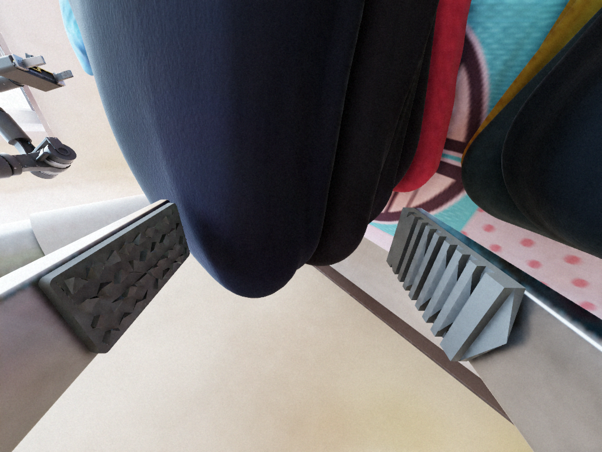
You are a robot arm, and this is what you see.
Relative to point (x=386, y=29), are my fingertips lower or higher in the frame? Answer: Lower.
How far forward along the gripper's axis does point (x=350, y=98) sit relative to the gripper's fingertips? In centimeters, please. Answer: Approx. 1.5 cm.
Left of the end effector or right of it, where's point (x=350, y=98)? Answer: Right.
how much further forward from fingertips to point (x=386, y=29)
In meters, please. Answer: Approx. 0.018 m.
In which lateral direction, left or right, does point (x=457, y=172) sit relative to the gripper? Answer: Right.
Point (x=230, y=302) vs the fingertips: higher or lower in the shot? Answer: Lower.
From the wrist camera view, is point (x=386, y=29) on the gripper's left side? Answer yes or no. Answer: No.
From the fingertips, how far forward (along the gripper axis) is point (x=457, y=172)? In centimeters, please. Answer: Approx. 10.5 cm.
